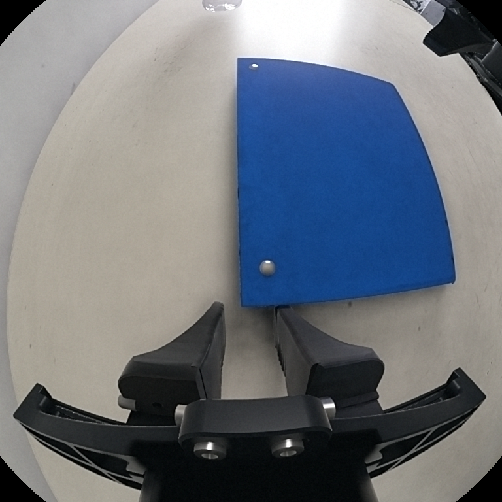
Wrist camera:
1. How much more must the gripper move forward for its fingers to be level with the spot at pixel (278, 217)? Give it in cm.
Measured along the approach axis, the fingertips are short of the spot at pixel (278, 217) by 0.5 cm.
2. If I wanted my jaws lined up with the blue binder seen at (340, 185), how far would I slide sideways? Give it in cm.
Compared with the fingertips, the blue binder seen at (340, 185) sits off to the side by 5.4 cm to the right.
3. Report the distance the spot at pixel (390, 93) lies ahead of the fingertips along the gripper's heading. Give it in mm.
In the gripper's forward direction, the gap from the tips to the spot at pixel (390, 93) measures 63 mm.
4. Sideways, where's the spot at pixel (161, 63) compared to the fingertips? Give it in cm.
The left/right gap between the gripper fingers and the spot at pixel (161, 63) measures 9.0 cm to the left.
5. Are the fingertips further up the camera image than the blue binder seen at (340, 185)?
No.
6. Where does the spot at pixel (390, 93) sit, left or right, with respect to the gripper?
In the photo, the spot at pixel (390, 93) is found to the right of the gripper.
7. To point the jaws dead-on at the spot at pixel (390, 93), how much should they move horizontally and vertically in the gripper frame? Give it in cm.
The in-plane displacement from the gripper axis to the spot at pixel (390, 93) amounts to 13.1 cm to the right and 16.4 cm up.
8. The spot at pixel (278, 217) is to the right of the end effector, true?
Yes.
